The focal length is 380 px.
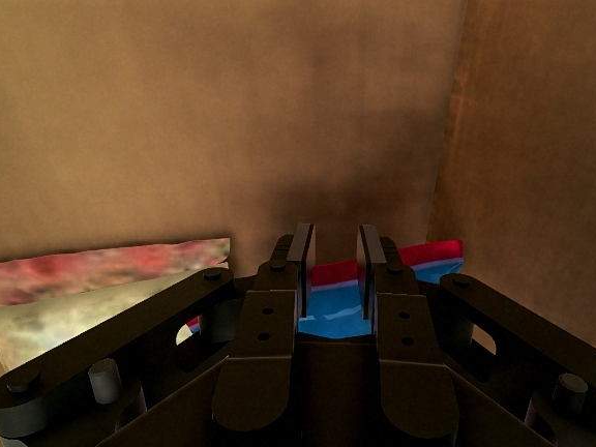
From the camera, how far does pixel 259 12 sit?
14.0 cm

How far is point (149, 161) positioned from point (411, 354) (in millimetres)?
130

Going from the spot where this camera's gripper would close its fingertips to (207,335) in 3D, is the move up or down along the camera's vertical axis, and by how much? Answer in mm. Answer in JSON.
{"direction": "down", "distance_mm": 21}

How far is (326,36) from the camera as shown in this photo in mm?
149

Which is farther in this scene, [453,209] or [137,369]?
[453,209]

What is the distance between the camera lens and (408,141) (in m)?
0.181

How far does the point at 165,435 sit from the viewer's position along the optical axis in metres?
0.064

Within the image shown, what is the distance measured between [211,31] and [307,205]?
85 mm

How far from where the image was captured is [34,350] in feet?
0.556

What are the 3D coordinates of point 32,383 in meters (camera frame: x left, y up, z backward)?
(0.049, -0.030, -0.074)

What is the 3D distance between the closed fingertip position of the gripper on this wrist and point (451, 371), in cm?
8.1

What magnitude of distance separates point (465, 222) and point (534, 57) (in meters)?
0.079

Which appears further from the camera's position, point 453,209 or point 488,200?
point 453,209

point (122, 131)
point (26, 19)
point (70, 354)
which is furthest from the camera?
point (122, 131)

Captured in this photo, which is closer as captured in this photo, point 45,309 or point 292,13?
point 292,13

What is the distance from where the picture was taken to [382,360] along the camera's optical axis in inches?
2.69

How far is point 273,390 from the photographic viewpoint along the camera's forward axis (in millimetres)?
61

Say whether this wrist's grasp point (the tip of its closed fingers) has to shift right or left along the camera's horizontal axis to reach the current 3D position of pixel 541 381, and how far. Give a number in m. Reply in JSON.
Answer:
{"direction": "right", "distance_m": 0.037}

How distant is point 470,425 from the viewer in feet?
0.206

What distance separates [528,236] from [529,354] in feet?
0.265

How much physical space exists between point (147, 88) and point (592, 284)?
0.174 metres

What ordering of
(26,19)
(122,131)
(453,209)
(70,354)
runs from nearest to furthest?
(70,354) < (26,19) < (122,131) < (453,209)

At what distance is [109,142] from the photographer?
0.152 meters

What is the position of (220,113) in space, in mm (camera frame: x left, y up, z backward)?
(31, 45, -155)

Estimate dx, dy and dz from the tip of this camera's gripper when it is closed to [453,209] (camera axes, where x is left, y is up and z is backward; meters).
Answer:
(-0.065, 0.019, -0.035)

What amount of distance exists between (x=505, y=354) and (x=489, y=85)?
0.373 feet

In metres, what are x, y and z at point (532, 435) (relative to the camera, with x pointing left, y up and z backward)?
(-0.040, -0.036, -0.061)
